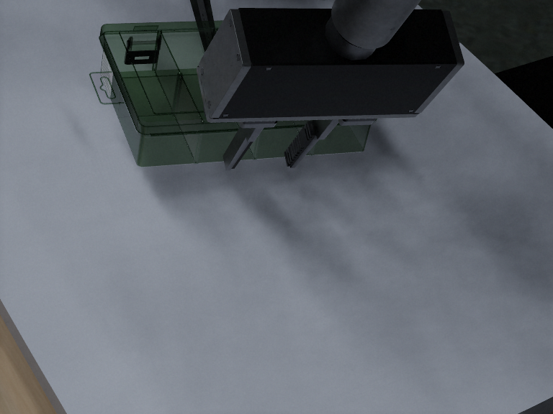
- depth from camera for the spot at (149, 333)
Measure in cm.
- roughly 98.6 centimetres
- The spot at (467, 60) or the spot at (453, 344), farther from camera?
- the spot at (467, 60)
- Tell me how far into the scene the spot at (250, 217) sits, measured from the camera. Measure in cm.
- roughly 108.1 centimetres
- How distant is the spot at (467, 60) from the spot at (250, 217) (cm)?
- roughly 29.2 centimetres
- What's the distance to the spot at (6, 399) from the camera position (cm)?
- roughly 96.0 centimetres
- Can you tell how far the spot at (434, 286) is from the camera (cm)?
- roughly 104.1 centimetres
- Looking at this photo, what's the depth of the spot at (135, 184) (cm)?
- roughly 109.8 centimetres
